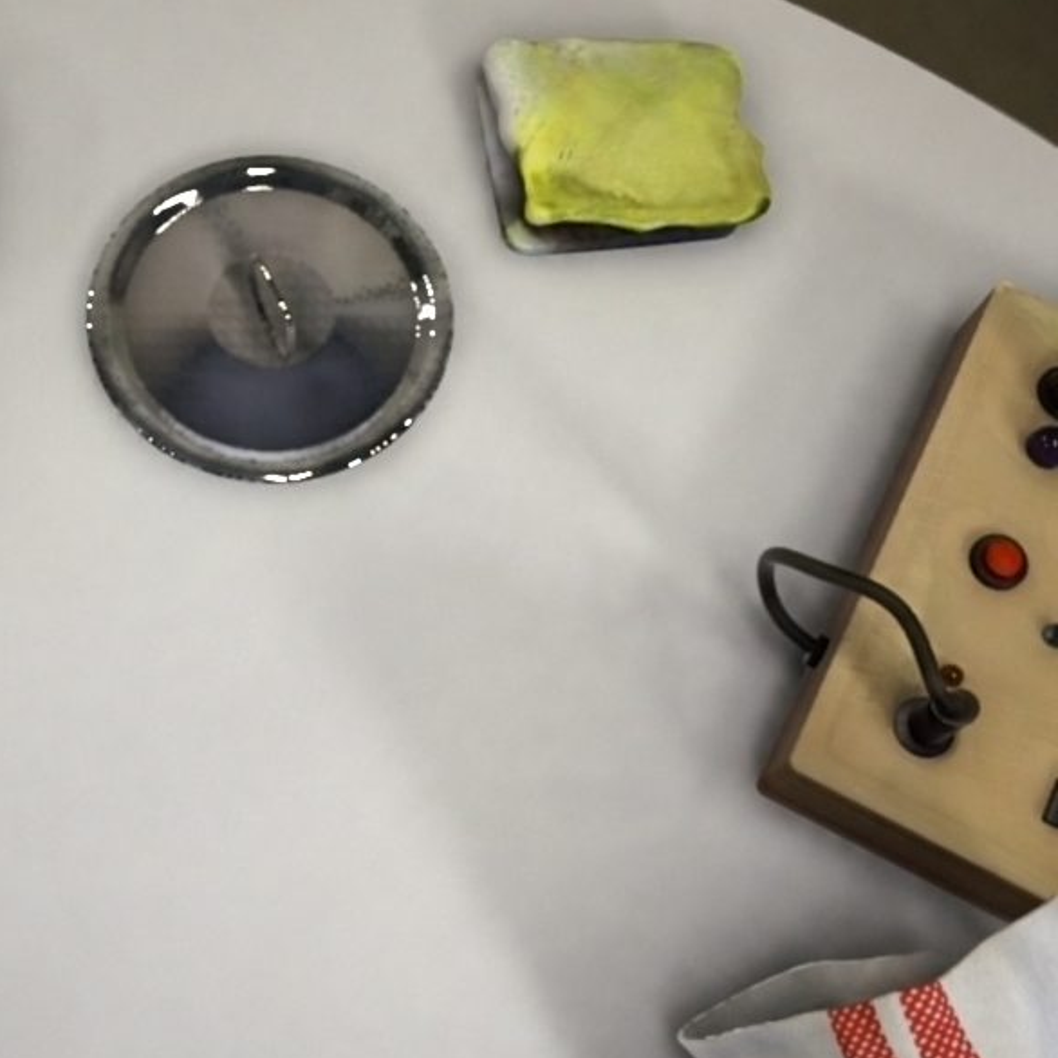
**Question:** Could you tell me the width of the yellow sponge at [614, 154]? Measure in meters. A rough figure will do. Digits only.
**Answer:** 0.07

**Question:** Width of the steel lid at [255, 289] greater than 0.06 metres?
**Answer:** Yes

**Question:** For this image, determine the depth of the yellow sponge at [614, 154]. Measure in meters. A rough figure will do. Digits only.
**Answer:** 0.47

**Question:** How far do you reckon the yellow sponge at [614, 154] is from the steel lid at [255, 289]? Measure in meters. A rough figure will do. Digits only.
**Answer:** 0.11

